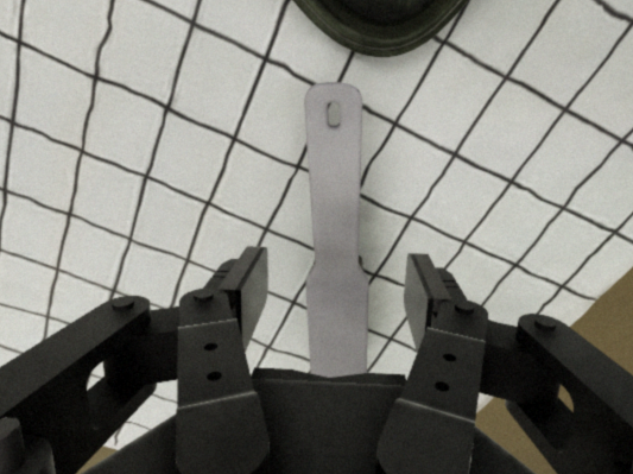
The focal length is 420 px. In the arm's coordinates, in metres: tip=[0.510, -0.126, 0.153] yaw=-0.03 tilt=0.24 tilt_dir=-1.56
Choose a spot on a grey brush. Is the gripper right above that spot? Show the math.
Grey brush: pixel (339, 260)
Where the gripper would land: (339, 199)
Gap right in the picture ≈ 0.001 m
Gap up in the picture ≈ -0.040 m
Picture right, in the arm's axes = (cos(yaw), sin(yaw)) = (cos(-0.03), sin(-0.03)) = (1.000, -0.030)
Picture up, in the arm's axes = (-sin(yaw), cos(yaw)) = (0.030, 1.000)
Move = gap right × picture right + gap up × picture up = 0.001 × (1.000, -0.030) + (-0.040) × (0.030, 1.000) = (0.000, -0.040) m
New position = tip + move = (0.510, -0.126) + (0.000, -0.040) = (0.510, -0.166) m
Distance to move = √(0.000² + (-0.040)²) = 0.040 m
Lined up (within 0.02 m)? 0.040 ≥ 0.02, so no
